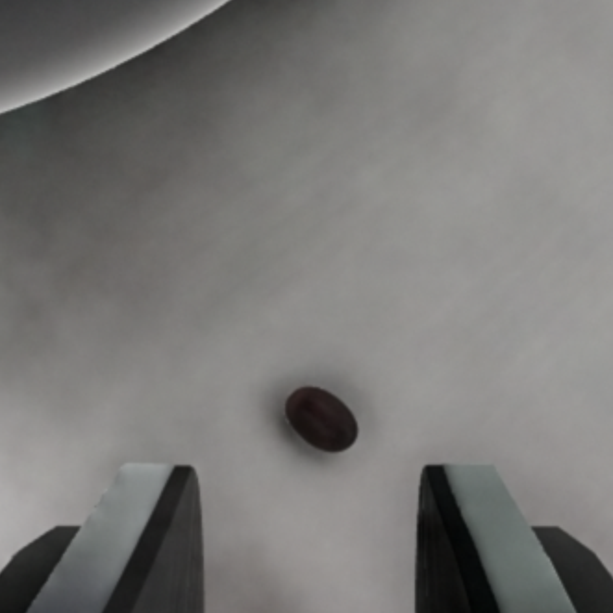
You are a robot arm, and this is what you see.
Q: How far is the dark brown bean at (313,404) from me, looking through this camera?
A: Roughly 11.7 centimeters.
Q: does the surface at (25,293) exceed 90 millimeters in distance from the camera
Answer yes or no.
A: Yes
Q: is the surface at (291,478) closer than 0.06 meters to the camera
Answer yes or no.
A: No
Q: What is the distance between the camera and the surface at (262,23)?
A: Roughly 11.8 centimeters from the viewpoint.
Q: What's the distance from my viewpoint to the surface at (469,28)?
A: I'd say 11.8 centimeters.
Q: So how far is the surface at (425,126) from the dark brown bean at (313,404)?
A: About 4.1 centimeters apart.
